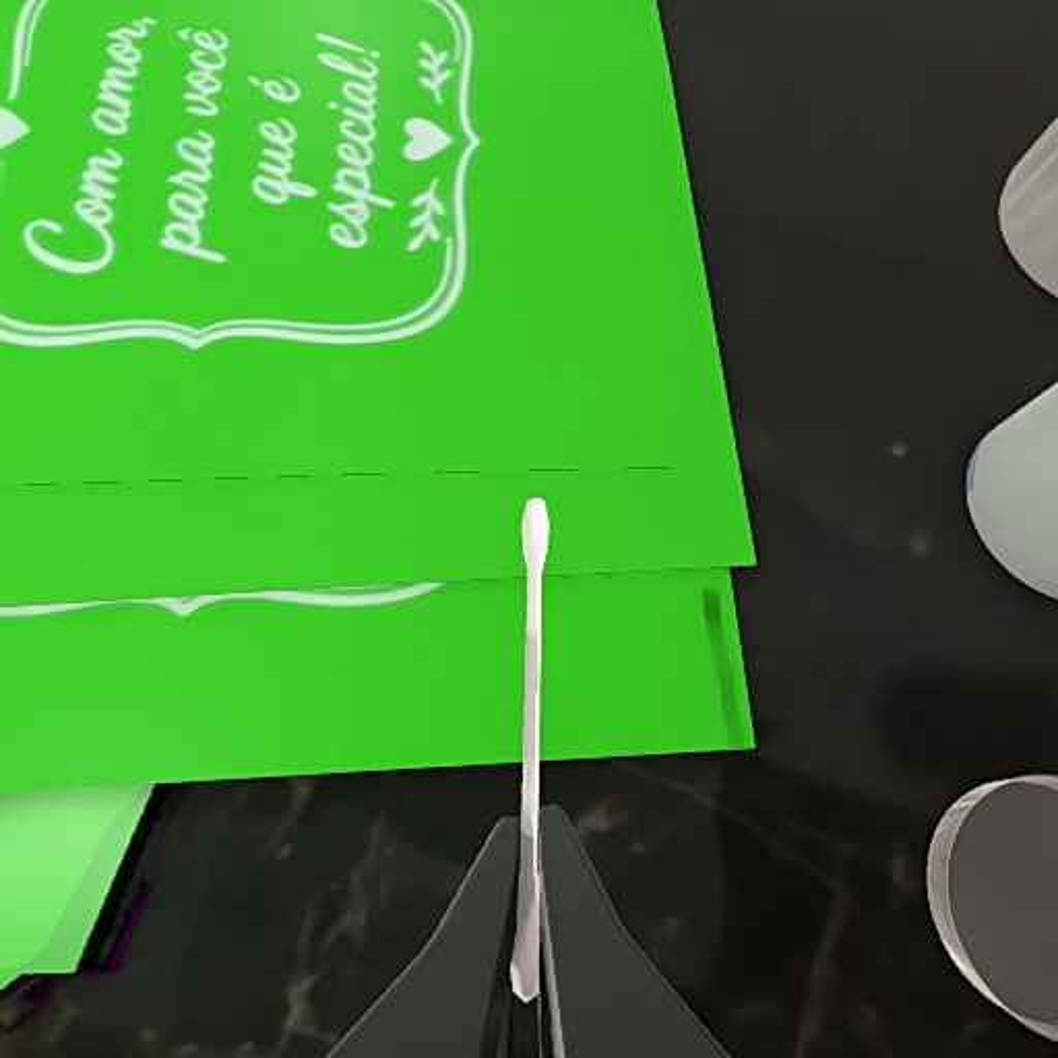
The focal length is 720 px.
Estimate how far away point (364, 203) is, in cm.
27.9
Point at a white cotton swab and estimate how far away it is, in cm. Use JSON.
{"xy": [525, 966], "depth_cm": 9.2}
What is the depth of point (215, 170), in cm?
28.1
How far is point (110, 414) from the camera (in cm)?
24.6
